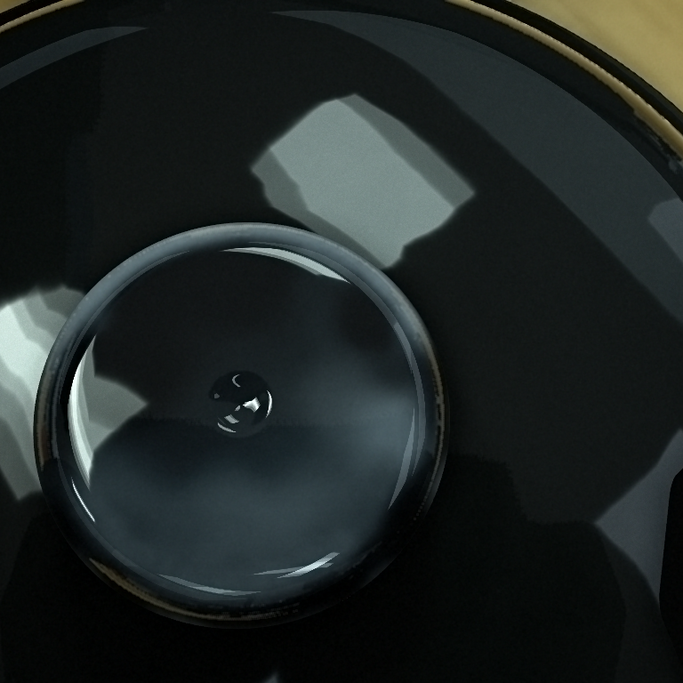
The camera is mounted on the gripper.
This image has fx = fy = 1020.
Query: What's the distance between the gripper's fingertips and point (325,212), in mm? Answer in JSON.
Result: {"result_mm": 34}
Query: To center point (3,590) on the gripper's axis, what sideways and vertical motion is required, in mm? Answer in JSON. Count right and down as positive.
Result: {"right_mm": -27, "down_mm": 8}
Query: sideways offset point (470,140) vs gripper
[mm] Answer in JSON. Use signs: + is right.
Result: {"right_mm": 13}
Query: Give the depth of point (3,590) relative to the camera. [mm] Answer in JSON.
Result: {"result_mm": 86}
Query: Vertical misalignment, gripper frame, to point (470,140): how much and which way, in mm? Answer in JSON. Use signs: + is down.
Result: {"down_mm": -25}
